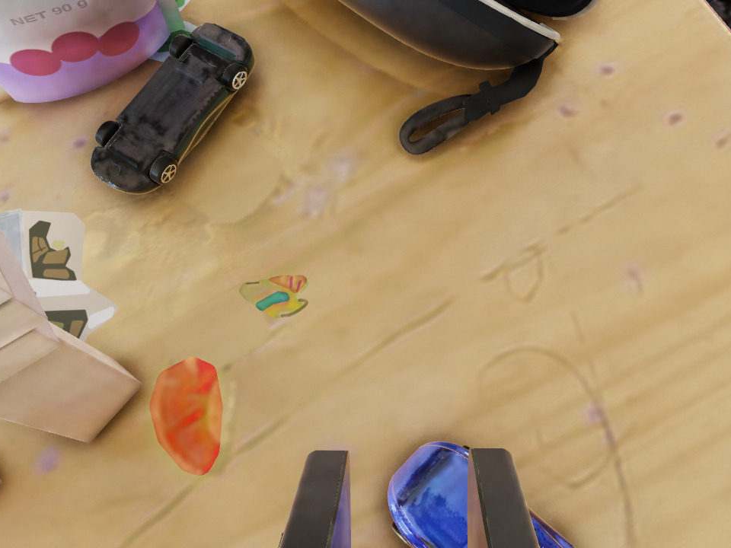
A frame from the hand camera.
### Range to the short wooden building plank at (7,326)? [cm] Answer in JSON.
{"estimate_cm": 15.4}

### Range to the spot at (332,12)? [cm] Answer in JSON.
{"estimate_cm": 29.6}

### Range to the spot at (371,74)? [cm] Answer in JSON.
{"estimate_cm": 28.5}

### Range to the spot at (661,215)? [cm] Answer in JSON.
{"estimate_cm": 26.0}

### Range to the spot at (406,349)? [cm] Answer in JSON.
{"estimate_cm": 24.8}

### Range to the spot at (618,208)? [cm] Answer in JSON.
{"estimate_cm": 26.2}

